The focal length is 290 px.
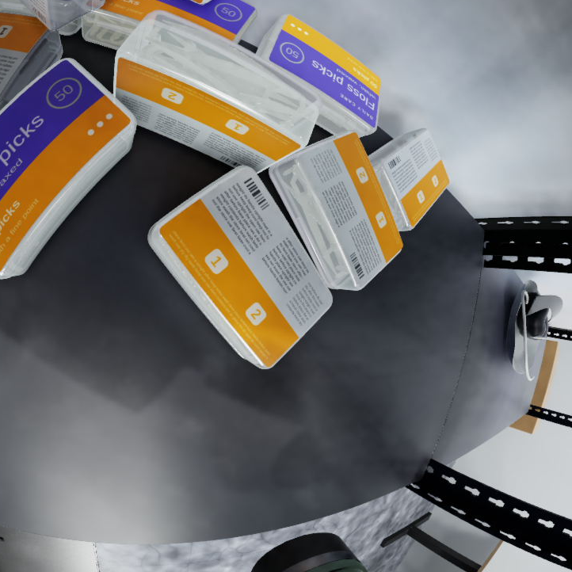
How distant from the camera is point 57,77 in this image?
74mm

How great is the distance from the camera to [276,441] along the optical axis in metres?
0.180

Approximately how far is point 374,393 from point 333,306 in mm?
93

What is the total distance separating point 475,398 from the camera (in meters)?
0.375

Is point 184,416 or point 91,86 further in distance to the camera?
point 184,416

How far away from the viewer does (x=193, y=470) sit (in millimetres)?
150

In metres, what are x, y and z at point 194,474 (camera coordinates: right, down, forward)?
(-0.057, 0.117, 0.150)

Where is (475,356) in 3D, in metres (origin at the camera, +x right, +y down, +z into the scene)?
(0.269, 0.099, 0.348)

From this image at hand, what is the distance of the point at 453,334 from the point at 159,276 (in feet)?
1.007

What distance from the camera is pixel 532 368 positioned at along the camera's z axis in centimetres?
67.8

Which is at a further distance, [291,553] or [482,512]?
[482,512]

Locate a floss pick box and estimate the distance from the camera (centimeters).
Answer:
(330, 219), 15.1 centimeters

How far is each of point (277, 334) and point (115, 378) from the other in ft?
0.283

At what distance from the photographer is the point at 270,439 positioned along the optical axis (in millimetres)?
177

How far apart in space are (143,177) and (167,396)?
0.115 metres

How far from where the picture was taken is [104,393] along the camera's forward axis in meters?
0.123

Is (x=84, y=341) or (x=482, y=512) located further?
(x=482, y=512)

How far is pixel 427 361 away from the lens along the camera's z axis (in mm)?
269
